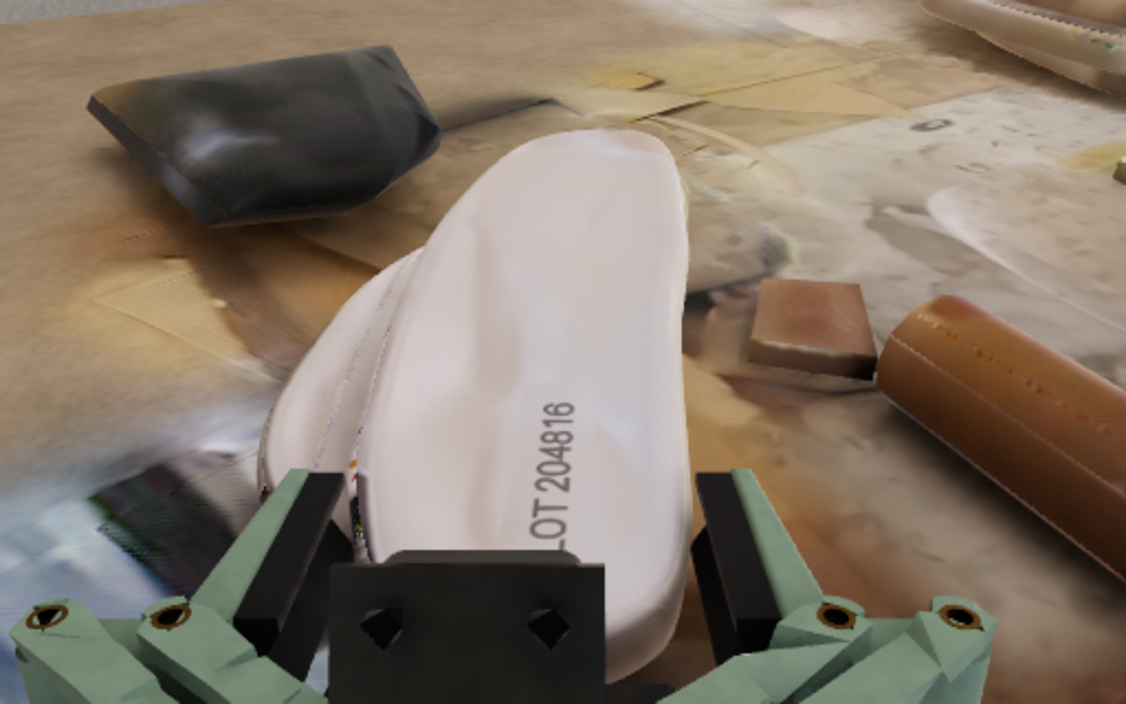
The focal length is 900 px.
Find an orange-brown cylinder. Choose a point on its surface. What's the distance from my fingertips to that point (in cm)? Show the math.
Where the fingertips would meet: pixel (523, 481), depth ≈ 21.2 cm
Orange-brown cylinder: pixel (1019, 410), depth ≈ 24.8 cm
Ahead = object depth − fingertip depth = 24.8 − 21.2 = 3.6 cm
Right of the fingertips ≈ 13.6 cm
Down from the fingertips ≈ -1.5 cm
Straight-line distance = √(ahead² + right² + down²) = √(3.6² + 13.6² + (-1.5)²) = 14.1 cm
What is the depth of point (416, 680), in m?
0.087
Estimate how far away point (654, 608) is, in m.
0.177
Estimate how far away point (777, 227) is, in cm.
42.6
